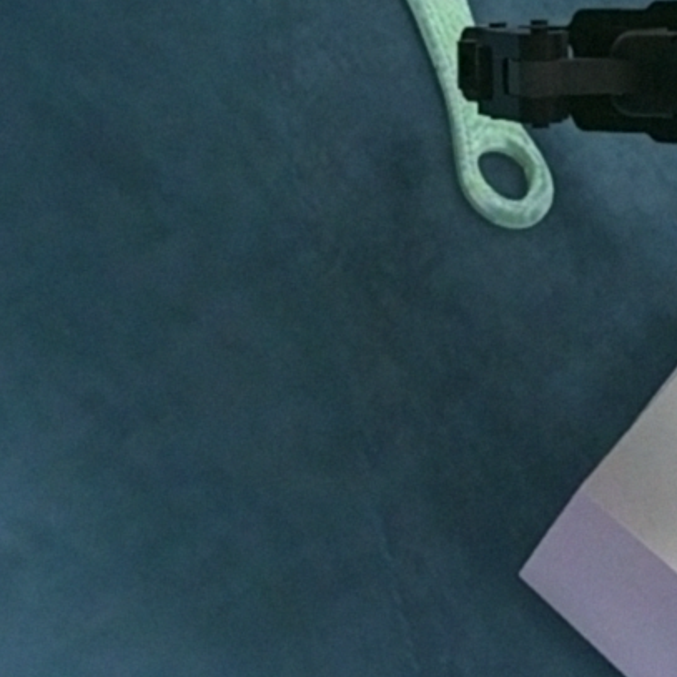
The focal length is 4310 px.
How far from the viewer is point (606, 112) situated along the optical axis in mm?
1193

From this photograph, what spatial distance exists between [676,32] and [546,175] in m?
0.13

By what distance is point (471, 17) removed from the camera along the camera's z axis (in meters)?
1.31

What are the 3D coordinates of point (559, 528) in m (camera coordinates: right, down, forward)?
(0.061, 0.052, 1.187)

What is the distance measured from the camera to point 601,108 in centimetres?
119.3

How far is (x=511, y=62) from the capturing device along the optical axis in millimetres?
1159

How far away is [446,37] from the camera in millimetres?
1296

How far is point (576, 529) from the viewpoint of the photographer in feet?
3.88

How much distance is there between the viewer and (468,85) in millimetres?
1237

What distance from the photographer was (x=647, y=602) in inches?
46.62

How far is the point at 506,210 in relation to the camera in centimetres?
126.9

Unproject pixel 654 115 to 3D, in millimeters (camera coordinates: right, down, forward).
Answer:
(84, -60, 1153)

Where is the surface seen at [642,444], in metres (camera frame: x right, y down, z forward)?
(0.084, 0.029, 1.190)
